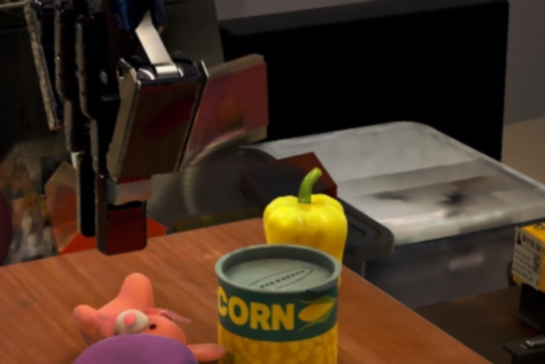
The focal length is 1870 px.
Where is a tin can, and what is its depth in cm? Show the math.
Pixel: (301, 328)
Endpoints: (218, 334), (336, 335)
Size in the image = √((336 − 218)² + (335 − 334)²) = 118 px
True size ≈ 6.2 cm
Depth = focal length × true size ÷ size in the image = 1870 × 6.2 ÷ 118 = 98.3 cm
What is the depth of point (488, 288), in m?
2.555
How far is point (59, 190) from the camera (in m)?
2.501
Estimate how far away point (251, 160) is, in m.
2.652
